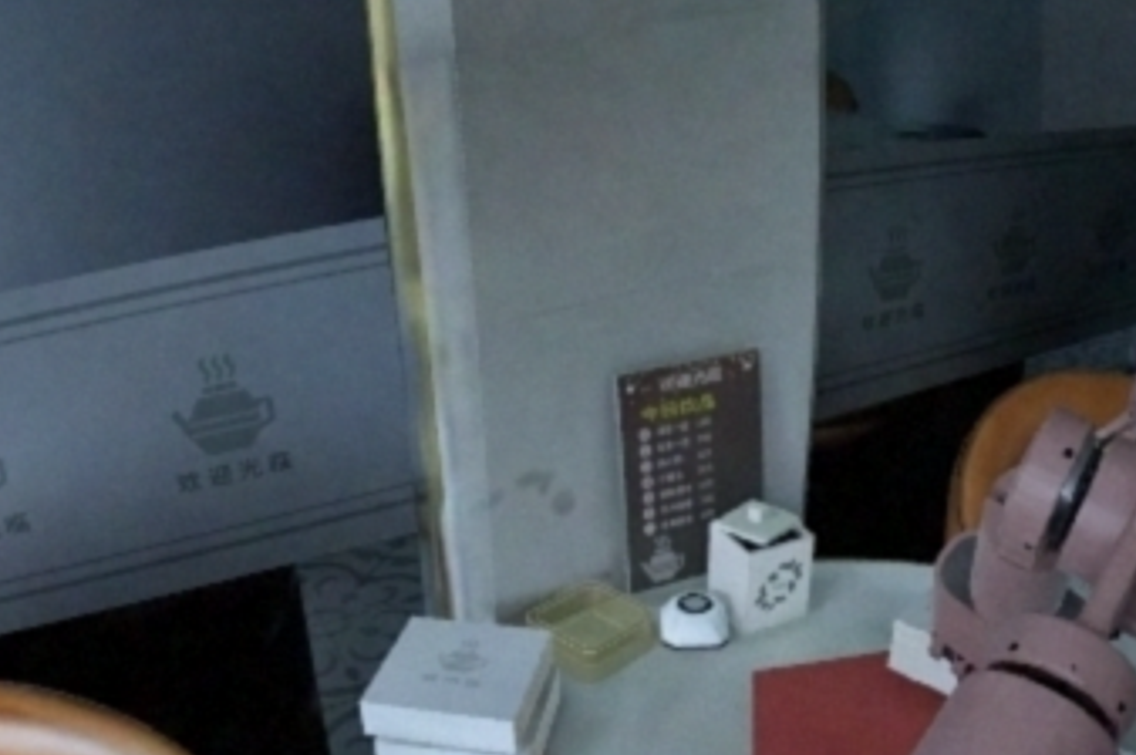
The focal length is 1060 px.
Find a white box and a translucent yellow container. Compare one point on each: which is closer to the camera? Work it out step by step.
White box: pixel (450, 692), depth ≈ 77.0 cm
Translucent yellow container: pixel (594, 638), depth ≈ 90.8 cm
Comparison: 77.0 < 90.8
Answer: white box
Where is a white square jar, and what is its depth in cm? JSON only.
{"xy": [756, 581], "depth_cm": 87.7}
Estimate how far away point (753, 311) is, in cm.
94.4
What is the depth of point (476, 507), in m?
0.928
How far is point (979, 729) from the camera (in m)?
0.289
